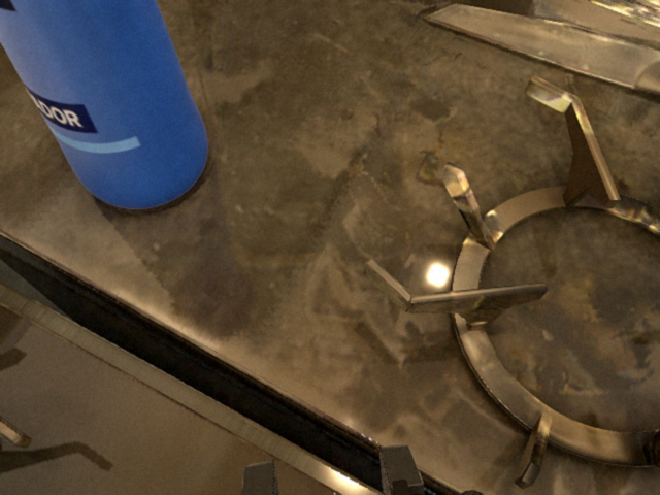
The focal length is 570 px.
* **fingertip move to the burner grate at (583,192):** 13.0 cm right; 5.6 cm up; 11.0 cm forward.
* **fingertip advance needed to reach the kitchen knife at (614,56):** 19.5 cm.
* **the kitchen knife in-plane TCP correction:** 18.6 cm right; 11.6 cm up.
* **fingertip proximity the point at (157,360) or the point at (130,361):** The point at (130,361).
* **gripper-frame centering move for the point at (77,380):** 11.8 cm left; 4.2 cm down.
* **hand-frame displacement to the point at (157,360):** 13.8 cm left; 17.5 cm down; 38.0 cm forward.
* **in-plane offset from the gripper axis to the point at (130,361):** 9.3 cm left; 3.7 cm down.
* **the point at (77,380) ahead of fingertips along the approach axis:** 12.8 cm.
